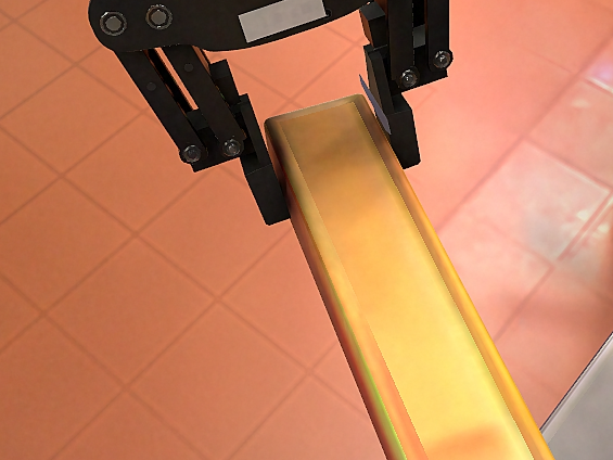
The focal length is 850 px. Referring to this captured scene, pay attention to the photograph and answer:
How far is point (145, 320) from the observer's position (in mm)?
1031

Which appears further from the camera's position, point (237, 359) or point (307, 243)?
point (237, 359)

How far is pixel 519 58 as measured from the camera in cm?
124.3

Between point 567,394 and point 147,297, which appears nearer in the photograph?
point 567,394

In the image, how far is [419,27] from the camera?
233 mm

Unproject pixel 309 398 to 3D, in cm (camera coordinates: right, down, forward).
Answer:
(0.4, 19.1, 96.5)

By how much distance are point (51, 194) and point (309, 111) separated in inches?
37.69

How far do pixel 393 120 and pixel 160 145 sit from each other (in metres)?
0.979

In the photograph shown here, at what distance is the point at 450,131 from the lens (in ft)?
3.841

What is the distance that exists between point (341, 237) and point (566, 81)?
1088 millimetres

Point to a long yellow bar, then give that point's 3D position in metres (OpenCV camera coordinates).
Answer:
[435, 357], at (0.028, 0.028, 0.185)

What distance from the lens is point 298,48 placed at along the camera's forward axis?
1274 millimetres

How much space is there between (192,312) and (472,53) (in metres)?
0.575

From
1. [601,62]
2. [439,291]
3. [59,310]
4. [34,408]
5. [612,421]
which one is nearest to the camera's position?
[439,291]

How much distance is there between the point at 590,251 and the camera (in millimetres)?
1053

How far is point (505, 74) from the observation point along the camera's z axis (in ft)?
4.023

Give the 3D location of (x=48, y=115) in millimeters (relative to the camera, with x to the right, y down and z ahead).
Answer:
(-369, -164, 1222)

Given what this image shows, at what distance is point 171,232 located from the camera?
110.0 centimetres
